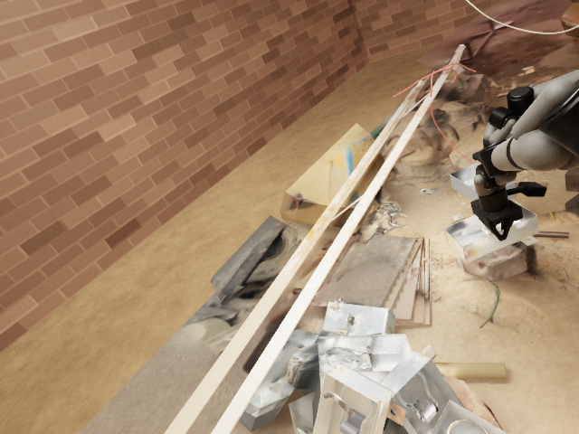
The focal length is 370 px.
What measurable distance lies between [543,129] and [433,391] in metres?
0.505

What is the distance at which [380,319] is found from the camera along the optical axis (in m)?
0.968

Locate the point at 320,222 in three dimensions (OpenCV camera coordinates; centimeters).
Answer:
(8.9, 1.7, 105.6)

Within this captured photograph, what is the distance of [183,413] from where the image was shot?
72.3 cm

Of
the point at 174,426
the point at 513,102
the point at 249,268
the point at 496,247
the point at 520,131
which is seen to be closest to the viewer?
the point at 520,131

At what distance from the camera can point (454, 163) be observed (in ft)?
5.086

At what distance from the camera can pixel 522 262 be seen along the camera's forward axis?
98.5cm

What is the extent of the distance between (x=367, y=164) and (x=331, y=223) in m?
0.355

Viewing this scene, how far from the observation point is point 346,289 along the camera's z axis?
1138mm

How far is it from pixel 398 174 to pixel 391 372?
1.076 m

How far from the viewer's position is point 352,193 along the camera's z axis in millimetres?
1334

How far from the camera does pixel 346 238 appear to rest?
31.04 inches

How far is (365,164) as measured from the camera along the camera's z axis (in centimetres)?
122.7

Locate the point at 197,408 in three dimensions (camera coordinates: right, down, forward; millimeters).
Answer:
(-178, 370, 718)

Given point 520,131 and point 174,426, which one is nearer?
point 520,131

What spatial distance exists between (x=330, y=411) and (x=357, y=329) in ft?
1.056

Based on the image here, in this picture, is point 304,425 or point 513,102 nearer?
point 304,425

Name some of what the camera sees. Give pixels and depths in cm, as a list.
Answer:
- long whitish beam [185, 419]: 71.0 cm
- silver metal box [468, 230]: 99.1 cm
